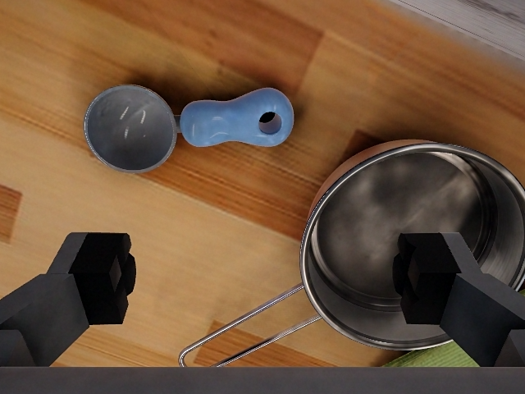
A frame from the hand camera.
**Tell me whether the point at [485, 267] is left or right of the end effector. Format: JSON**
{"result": "right"}

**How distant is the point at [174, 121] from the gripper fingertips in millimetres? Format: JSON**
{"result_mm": 82}

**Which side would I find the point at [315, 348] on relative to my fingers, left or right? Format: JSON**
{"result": "right"}

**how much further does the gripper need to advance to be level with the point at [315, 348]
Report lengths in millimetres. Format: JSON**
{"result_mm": 61}

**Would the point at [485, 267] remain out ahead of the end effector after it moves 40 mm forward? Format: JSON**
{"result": true}

